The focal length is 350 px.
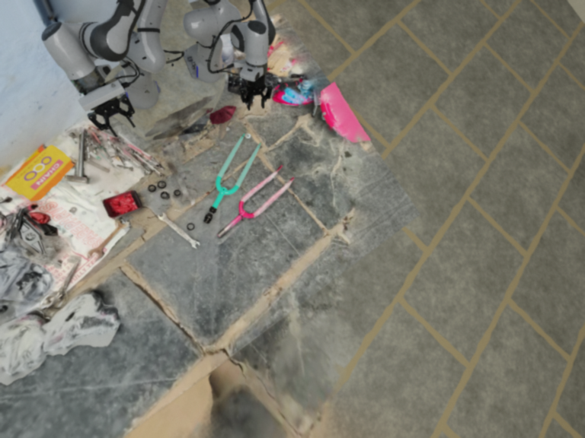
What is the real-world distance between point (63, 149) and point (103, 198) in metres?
0.31

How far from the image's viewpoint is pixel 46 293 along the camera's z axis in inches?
60.30

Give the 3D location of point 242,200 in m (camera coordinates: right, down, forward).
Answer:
(-0.266, -0.100, 1.885)

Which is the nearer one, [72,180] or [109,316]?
[109,316]

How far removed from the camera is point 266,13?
4.512 feet

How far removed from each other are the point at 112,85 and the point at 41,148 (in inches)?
35.96

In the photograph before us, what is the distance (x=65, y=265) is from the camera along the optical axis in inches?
62.71

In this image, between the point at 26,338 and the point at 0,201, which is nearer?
the point at 26,338

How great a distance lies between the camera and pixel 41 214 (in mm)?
1596

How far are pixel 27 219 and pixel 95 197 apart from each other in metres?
0.29

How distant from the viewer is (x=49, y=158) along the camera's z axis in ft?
5.43

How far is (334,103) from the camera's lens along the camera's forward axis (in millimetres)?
2186

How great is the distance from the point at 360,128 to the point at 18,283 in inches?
76.46

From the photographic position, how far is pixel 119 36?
100.6 centimetres

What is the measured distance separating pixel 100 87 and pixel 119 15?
0.22 meters

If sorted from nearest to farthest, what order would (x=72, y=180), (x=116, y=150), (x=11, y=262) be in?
1. (x=11, y=262)
2. (x=72, y=180)
3. (x=116, y=150)

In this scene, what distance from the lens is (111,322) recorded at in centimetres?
152.7

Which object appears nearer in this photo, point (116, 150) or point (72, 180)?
point (72, 180)

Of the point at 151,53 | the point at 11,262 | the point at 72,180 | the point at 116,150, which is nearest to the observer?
the point at 151,53

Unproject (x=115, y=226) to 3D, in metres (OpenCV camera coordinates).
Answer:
(-0.850, 0.035, 1.694)

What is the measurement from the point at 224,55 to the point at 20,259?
1.42 metres

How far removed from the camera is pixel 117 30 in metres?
1.00

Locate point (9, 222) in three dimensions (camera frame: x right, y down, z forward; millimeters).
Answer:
(-1259, 15, 1571)
